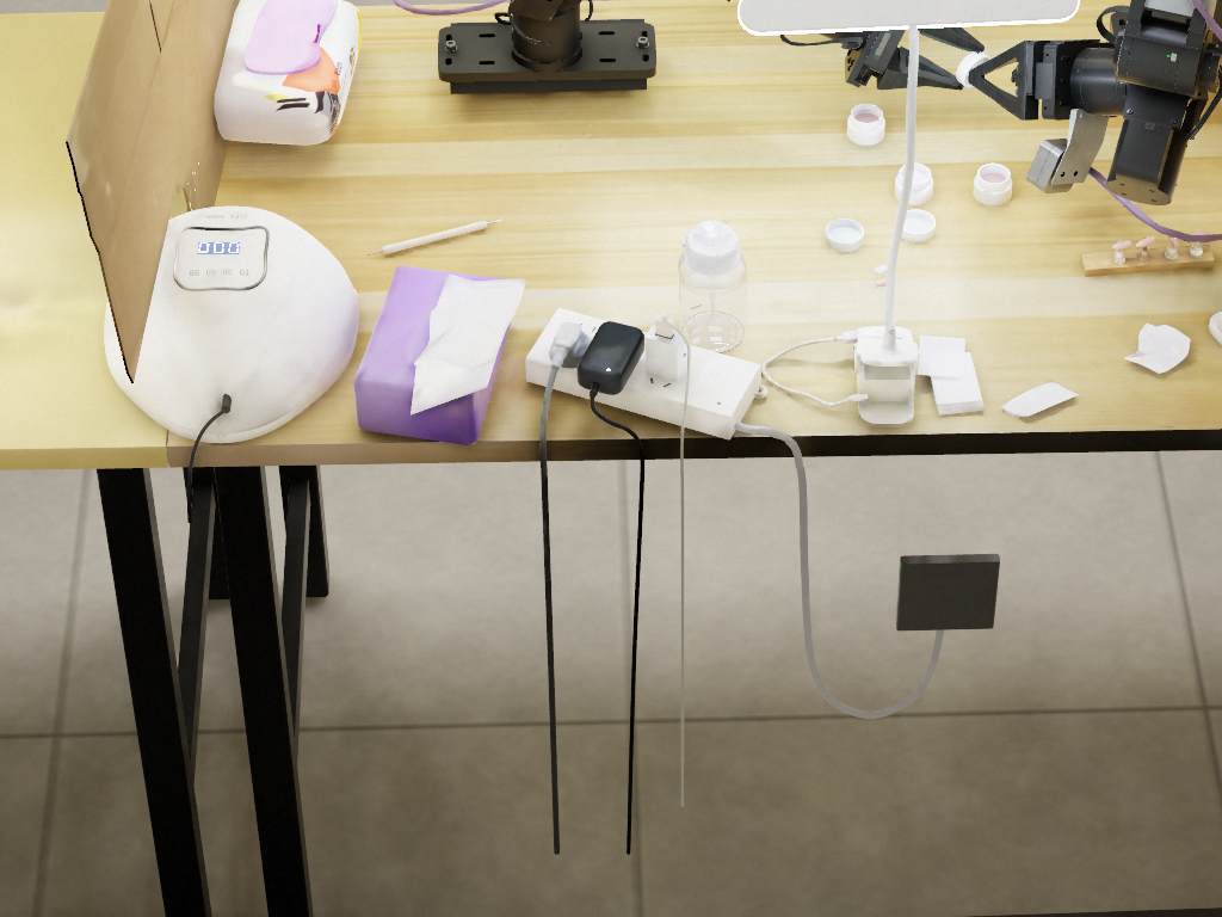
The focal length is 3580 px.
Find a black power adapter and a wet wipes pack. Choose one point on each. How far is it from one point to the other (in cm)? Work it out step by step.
Black power adapter: at (624, 352), depth ~ 297.1 cm
Wet wipes pack: at (302, 61), depth ~ 321.5 cm
Difference in the image plane ~ 39.4 cm
Depth difference = 321.5 - 297.1 = 24.4 cm
Straight-line distance = sqrt(difference in the image plane**2 + depth difference**2) = sqrt(39.4**2 + 24.4**2) = 46.3 cm
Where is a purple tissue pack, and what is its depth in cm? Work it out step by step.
Position in the image: (445, 322)
Opposite edges: (372, 332), (497, 370)
Size in pixels = sqrt((497 - 372)**2 + (370 - 332)**2) = 131 px
Physical size ~ 11.1 cm
Depth = focal length * physical size / size in pixels = 3580 * 11.1 / 131 = 303.3 cm
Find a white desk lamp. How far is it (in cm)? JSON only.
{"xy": [877, 371], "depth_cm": 299.5}
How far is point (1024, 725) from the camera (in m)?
3.741
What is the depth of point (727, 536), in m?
3.940
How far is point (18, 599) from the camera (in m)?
3.882
